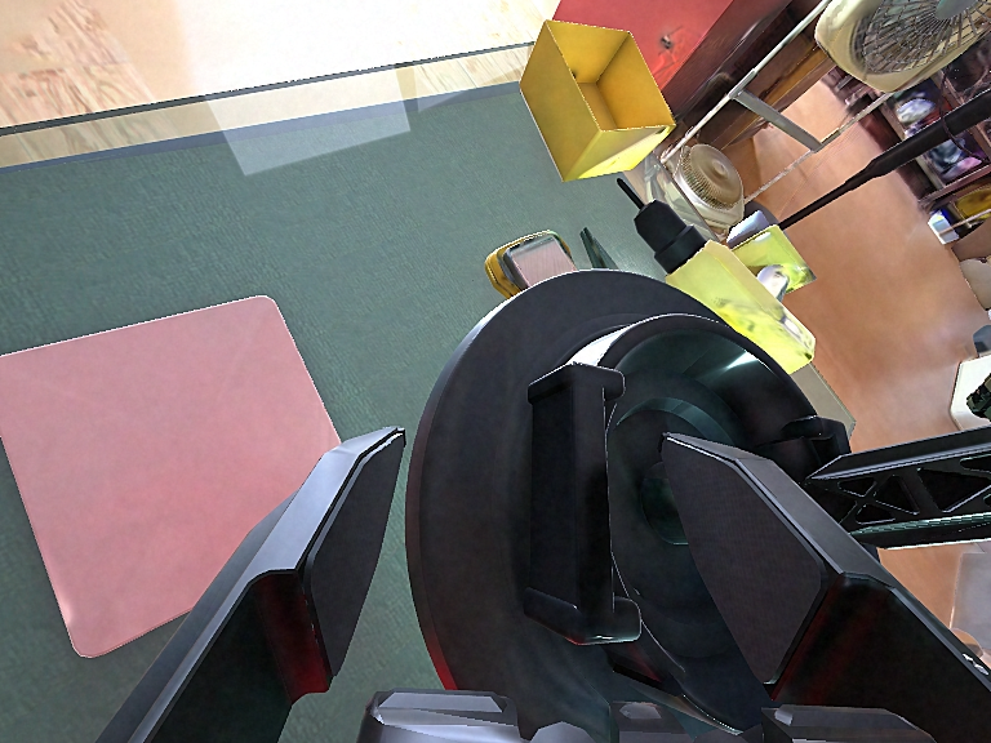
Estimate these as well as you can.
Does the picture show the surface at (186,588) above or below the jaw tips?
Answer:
Below.
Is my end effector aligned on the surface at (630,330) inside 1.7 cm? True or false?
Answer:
False.
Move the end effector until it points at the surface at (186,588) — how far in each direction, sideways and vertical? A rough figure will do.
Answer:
16 cm left, 11 cm down.
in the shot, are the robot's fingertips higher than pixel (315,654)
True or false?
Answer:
True.
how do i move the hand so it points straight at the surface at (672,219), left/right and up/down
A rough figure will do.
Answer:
15 cm right, 4 cm up.
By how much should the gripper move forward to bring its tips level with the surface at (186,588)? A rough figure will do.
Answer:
~3 cm.
